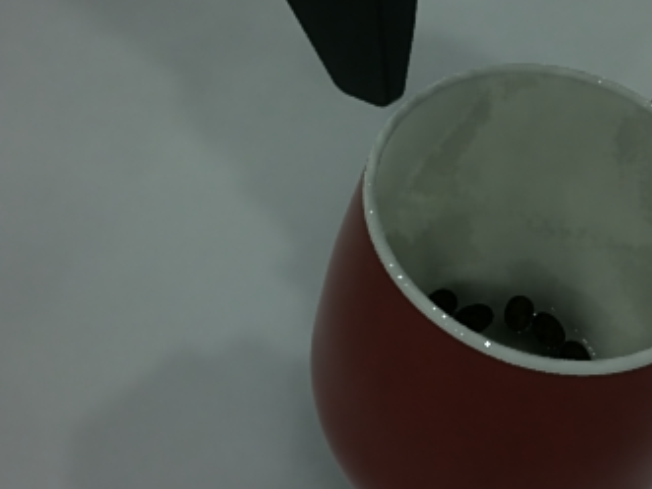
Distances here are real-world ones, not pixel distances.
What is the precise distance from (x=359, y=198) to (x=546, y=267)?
0.095 m

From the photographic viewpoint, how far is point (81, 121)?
0.371 metres

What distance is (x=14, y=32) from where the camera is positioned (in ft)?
1.284

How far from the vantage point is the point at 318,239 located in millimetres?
351

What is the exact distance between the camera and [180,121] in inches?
14.72

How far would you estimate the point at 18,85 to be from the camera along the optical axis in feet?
1.240

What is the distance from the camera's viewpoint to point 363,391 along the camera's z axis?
0.834ft

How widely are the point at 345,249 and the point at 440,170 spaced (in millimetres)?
52

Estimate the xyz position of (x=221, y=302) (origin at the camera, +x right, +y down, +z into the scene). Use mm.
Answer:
(-28, 16, 336)

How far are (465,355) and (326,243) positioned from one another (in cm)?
12.8

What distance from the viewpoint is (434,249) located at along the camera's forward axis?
1.058 ft

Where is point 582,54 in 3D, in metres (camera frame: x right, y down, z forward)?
(0.087, -0.065, 0.405)

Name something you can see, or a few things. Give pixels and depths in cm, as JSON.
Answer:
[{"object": "red cup", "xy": [544, 346], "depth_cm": 32.2}]

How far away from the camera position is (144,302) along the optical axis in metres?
0.334
